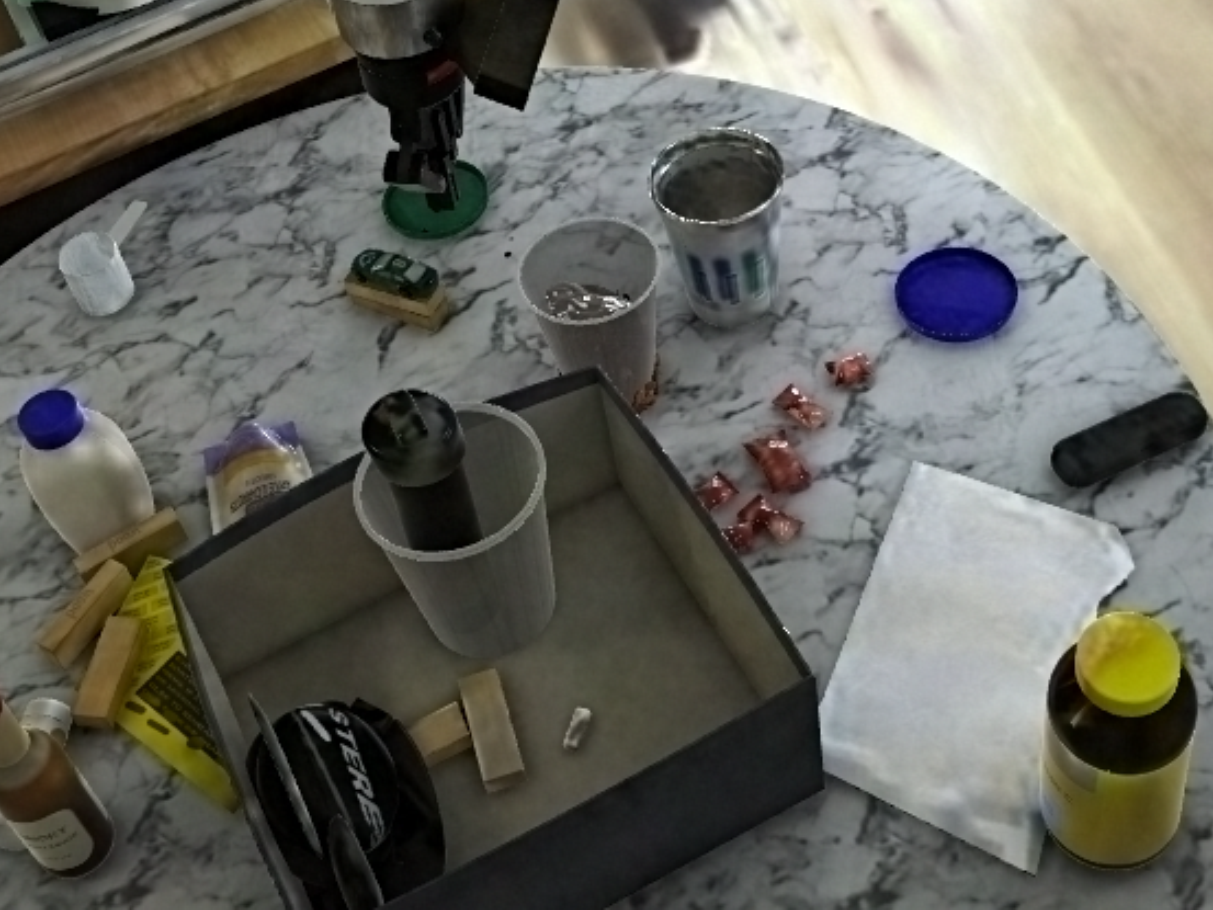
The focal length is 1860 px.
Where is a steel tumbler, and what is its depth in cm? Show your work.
Location: (716, 200)
Opposite edges: (716, 127), (716, 326)
Span in the image = 326 − 127 = 199 px
Physical span ≈ 14.5 cm
Depth = focal length × physical span ÷ span in the image = 1860 × 14.5 ÷ 199 = 135.5 cm
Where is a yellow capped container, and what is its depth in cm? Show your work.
Location: (1132, 799)
Opposite edges: (1042, 748), (1186, 772)
Span in the image = √((1186 − 1042)² + (772 − 748)²) = 146 px
Physical span ≈ 7.5 cm
Depth = focal length × physical span ÷ span in the image = 1860 × 7.5 ÷ 146 = 95.5 cm
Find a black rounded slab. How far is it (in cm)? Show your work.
Location: (1141, 428)
Opposite edges: (1055, 471), (1204, 406)
Span in the image = √((1204 − 1055)² + (471 − 406)²) = 163 px
Physical span ≈ 11.1 cm
Depth = focal length × physical span ÷ span in the image = 1860 × 11.1 ÷ 163 = 126.7 cm
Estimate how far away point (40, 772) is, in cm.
105.9
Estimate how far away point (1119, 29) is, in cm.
263.5
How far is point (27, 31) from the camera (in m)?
1.581
